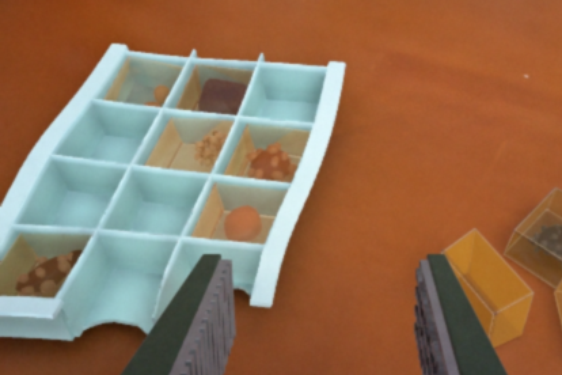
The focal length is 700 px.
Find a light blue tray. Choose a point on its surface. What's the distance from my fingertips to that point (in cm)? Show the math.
Where the fingertips would meet: pixel (324, 296), depth: about 18.3 cm
Light blue tray: pixel (118, 279), depth: about 25.6 cm
Ahead = object depth - fingertip depth = 25.6 - 18.3 = 7.3 cm
Right of the fingertips: about -7.8 cm
Down from the fingertips: about 0.4 cm
Total distance = sqrt(ahead^2 + right^2 + down^2) = sqrt(7.3^2 + (-7.8)^2 + 0.4^2) = 10.7 cm
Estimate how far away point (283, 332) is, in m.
0.249
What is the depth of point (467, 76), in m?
0.342
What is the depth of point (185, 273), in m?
0.249
